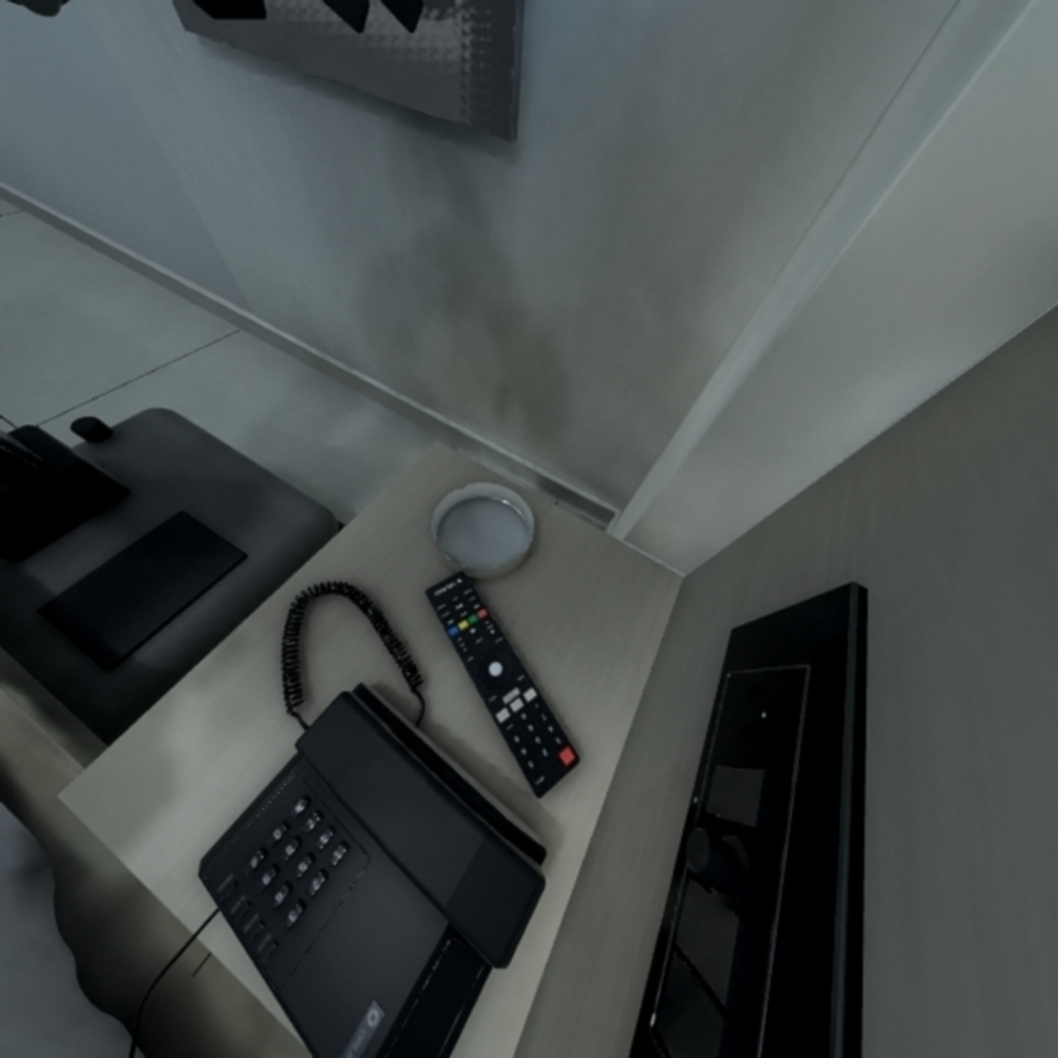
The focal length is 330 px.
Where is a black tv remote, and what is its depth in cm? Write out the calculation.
Pixel: (496, 683)
Opposite edges: (447, 578), (560, 781)
Span in pixels = √((560 − 447)² + (781 − 578)²) = 232 px
Actual span ≈ 20.6 cm
Depth = focal length × actual span / span in pixels = 330 × 20.6 / 232 = 29.3 cm
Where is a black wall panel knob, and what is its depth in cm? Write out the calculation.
Pixel: (738, 878)
Opposite edges: (706, 883), (750, 848)
Span in pixels = √((750 − 706)² + (883 − 848)²) = 56 px
Actual span ≈ 2.2 cm
Depth = focal length × actual span / span in pixels = 330 × 2.2 / 56 = 13.0 cm
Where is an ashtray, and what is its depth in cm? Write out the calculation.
Pixel: (463, 526)
Opposite edges: (431, 530), (533, 530)
Span in pixels = 533 − 431 = 102 px
Actual span ≈ 12.1 cm
Depth = focal length × actual span / span in pixels = 330 × 12.1 / 102 = 39.1 cm
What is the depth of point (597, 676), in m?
0.34
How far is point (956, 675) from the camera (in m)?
0.11
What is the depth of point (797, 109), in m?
0.30
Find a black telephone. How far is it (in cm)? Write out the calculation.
Pixel: (400, 825)
Opposite edges: (318, 717), (527, 926)
Span in pixels = √((527 − 318)² + (926 − 717)²) = 296 px
Actual span ≈ 19.2 cm
Depth = focal length × actual span / span in pixels = 330 × 19.2 / 296 = 21.4 cm
